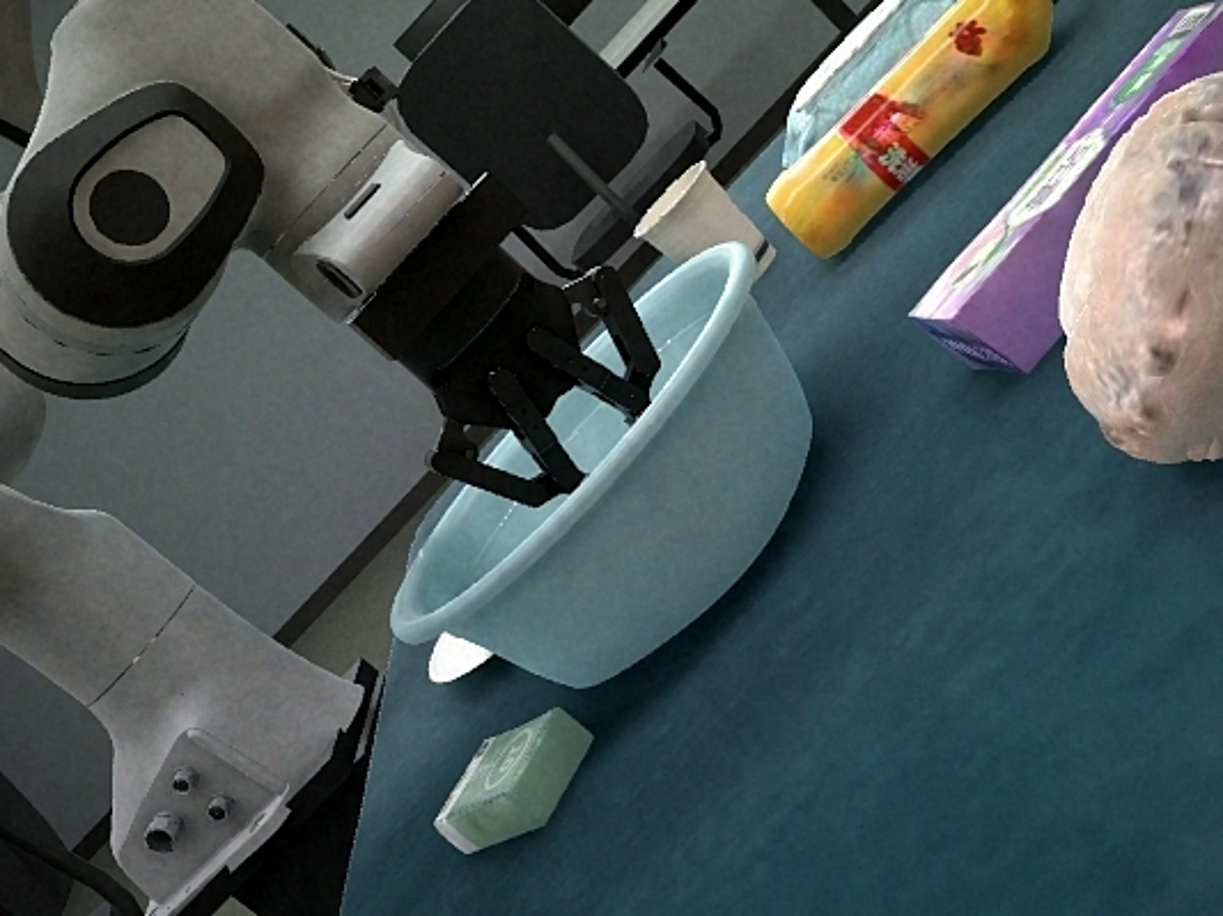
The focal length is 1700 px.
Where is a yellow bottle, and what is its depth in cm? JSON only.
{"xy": [944, 95], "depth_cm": 103.1}
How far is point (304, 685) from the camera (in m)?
1.180
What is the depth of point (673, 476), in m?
0.758
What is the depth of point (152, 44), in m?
0.741
